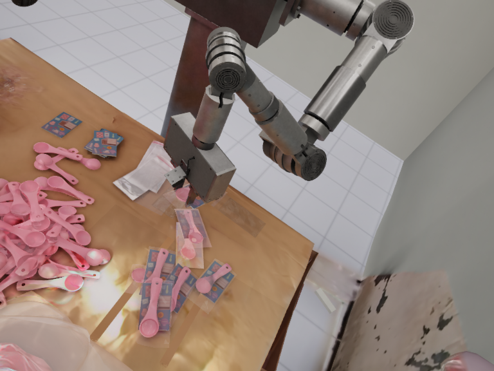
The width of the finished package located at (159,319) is 67 millimeters.
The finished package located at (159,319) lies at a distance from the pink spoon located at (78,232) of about 267 millimeters.
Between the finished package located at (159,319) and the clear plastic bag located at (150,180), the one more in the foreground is the finished package.
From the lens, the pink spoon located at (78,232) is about 790 millimeters away.
